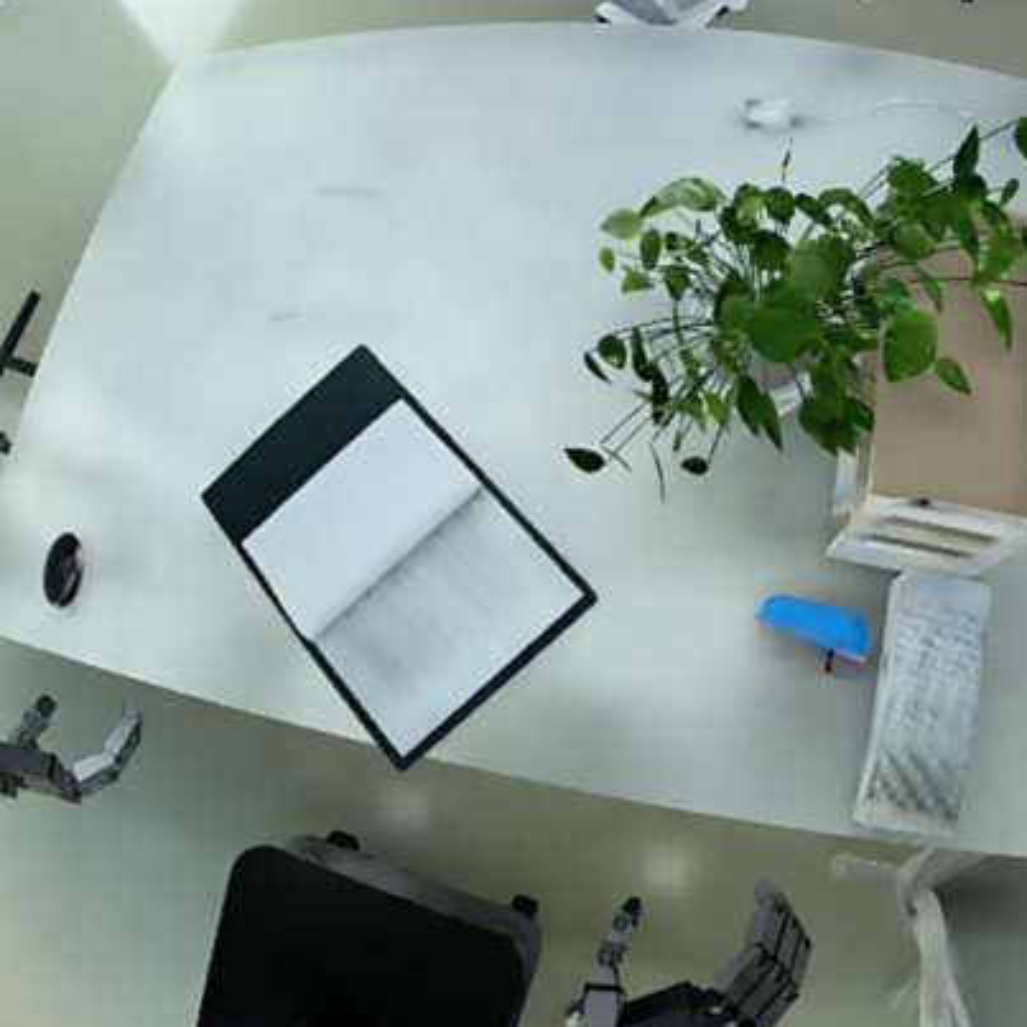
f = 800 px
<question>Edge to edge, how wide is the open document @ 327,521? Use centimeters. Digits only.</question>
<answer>31.7</answer>
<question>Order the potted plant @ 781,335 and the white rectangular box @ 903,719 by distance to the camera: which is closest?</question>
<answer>potted plant</answer>
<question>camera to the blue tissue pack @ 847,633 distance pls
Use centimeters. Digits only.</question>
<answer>81.5</answer>
